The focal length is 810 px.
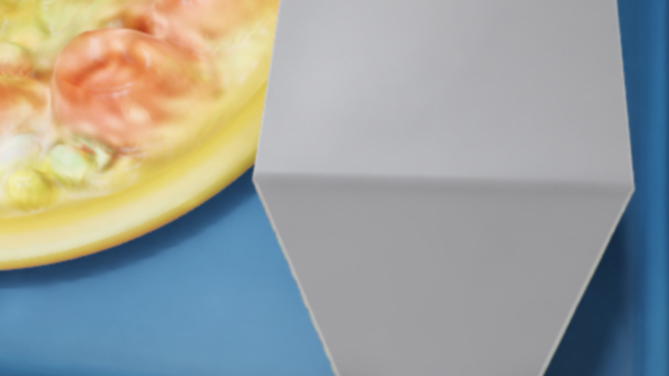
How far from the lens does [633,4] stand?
243 millimetres

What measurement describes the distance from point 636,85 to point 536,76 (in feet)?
0.253

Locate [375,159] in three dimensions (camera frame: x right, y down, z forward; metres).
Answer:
(0.009, -0.006, 0.164)

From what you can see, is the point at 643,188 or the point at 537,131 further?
the point at 643,188

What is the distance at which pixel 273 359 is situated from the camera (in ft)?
0.679

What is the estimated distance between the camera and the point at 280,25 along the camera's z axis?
0.594 ft

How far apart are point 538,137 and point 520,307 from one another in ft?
0.144

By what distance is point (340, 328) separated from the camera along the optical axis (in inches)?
5.21

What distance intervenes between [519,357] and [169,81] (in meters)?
0.127

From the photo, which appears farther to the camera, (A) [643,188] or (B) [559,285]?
(A) [643,188]

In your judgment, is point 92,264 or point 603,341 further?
point 92,264

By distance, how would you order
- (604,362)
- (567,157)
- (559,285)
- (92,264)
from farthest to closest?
(92,264) > (604,362) > (567,157) > (559,285)

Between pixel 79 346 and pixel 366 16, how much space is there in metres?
0.109

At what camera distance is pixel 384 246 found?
14.7 centimetres

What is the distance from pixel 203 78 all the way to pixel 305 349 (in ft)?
0.255

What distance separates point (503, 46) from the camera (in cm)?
17.2

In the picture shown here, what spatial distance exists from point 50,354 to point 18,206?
0.037 metres

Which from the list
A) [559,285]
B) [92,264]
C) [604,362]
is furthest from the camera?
[92,264]

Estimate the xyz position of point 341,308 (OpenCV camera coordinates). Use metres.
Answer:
(0.002, 0.020, 0.136)

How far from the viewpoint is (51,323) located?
21.8 cm

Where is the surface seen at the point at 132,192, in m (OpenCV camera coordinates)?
(-0.050, 0.001, 0.215)

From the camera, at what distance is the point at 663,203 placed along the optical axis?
204 mm

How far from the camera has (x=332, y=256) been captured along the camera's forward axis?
146 millimetres
